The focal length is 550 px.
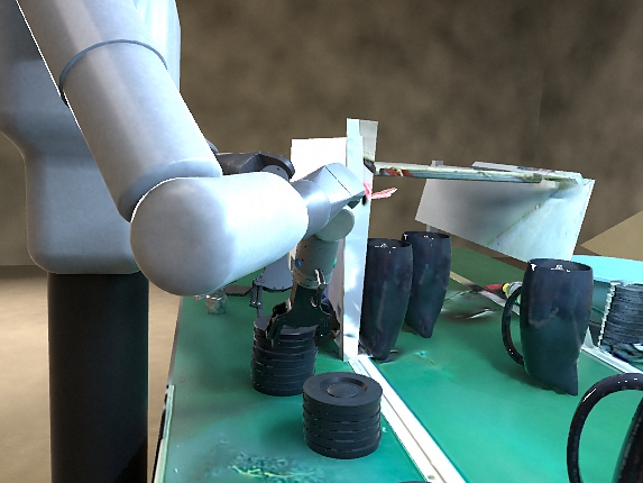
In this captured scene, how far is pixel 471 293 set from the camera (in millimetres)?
1674

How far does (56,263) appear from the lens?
699 millimetres

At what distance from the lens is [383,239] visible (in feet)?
3.857

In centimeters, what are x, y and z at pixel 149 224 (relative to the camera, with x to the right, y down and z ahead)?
(-12.0, -1.2, 39.3)

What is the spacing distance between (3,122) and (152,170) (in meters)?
0.341

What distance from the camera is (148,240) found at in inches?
15.55

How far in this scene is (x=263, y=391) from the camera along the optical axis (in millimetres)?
933

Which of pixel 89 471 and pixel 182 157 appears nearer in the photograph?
pixel 182 157

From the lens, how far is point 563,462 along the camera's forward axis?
75.1cm

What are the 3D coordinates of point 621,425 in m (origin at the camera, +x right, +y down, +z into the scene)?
(0.488, 0.299, 0.863)

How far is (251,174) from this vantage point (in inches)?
19.12

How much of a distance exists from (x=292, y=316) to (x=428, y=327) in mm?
511

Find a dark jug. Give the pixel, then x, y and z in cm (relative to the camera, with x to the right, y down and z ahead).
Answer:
(559,320), at (41.7, 13.9, 93.4)

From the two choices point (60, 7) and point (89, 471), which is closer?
point (60, 7)

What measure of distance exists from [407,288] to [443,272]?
168 mm

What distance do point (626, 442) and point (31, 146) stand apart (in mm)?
703

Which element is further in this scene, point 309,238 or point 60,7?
point 309,238

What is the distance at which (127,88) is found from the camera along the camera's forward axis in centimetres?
42.2
